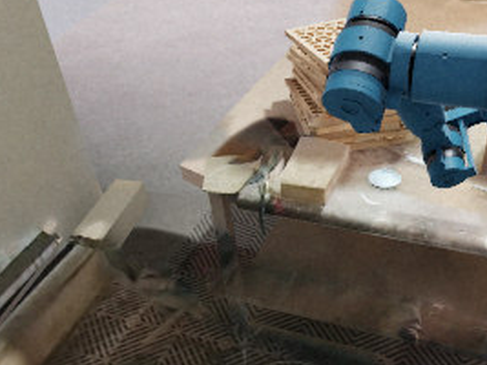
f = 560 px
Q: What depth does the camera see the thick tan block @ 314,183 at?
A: ~1.42 m
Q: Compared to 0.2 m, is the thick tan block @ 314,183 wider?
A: No
